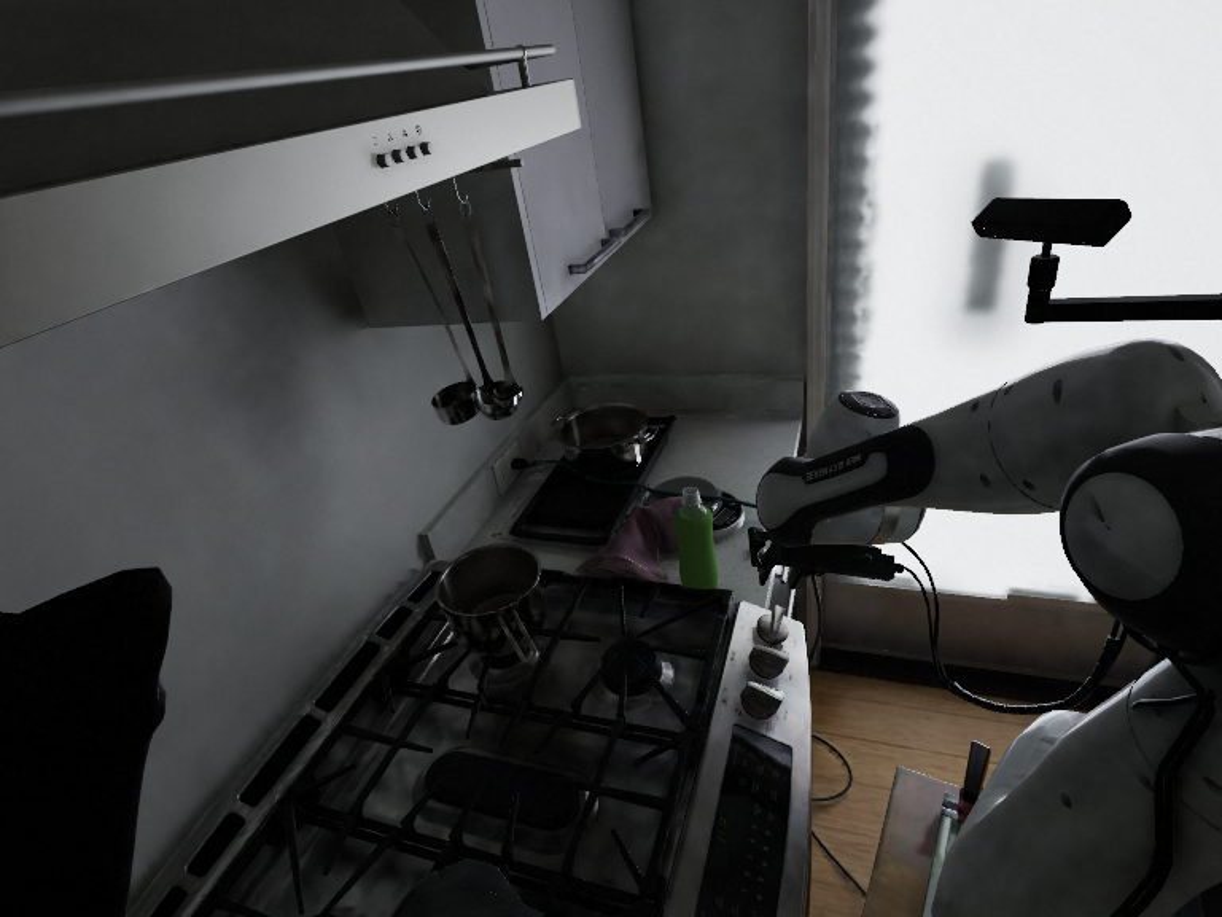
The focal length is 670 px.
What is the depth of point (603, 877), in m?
0.82
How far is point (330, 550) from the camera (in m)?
1.07
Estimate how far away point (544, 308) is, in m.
1.02
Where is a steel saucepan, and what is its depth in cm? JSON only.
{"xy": [482, 600], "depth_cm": 116.2}
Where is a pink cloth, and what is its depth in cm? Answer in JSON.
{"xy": [645, 522], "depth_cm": 125.6}
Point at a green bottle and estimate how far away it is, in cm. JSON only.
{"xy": [691, 532], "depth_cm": 109.3}
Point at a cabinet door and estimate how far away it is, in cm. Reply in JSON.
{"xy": [611, 126], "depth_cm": 126.9}
